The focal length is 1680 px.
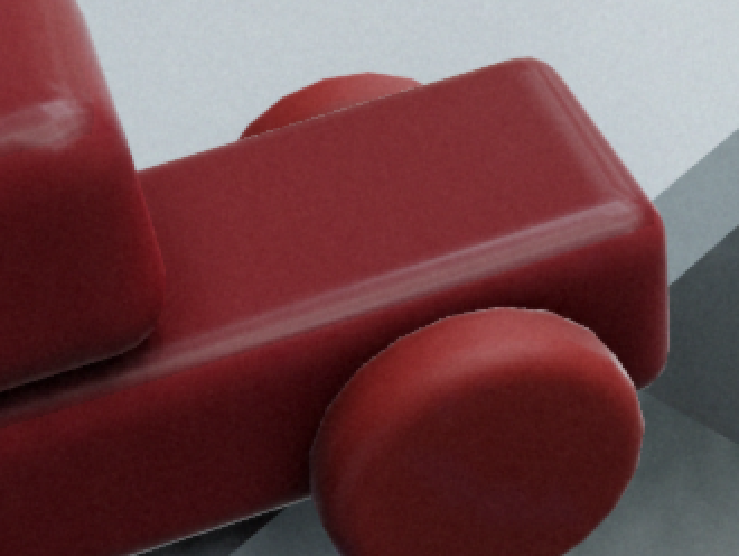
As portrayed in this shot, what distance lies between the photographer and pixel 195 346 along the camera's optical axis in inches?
6.51

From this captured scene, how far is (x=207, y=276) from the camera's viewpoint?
17.2cm

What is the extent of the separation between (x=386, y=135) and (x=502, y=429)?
3.8cm

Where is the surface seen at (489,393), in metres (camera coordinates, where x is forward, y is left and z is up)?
(0.163, -0.012, -0.011)

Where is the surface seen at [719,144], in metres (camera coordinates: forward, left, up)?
(0.238, -0.049, 0.019)

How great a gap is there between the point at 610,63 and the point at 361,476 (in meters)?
0.111

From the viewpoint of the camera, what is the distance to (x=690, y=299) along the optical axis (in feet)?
1.963

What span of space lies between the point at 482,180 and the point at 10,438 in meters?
0.056

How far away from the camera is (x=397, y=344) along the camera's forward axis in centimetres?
16.6

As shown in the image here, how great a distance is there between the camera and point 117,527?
0.173m

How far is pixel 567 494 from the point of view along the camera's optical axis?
176 mm

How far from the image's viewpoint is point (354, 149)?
0.185m

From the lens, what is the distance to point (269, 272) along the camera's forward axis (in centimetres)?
17.2

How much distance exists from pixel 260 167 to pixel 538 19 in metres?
0.096

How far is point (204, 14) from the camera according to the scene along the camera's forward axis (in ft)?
0.928

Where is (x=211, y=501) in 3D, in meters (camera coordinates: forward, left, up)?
(0.175, 0.017, -0.023)
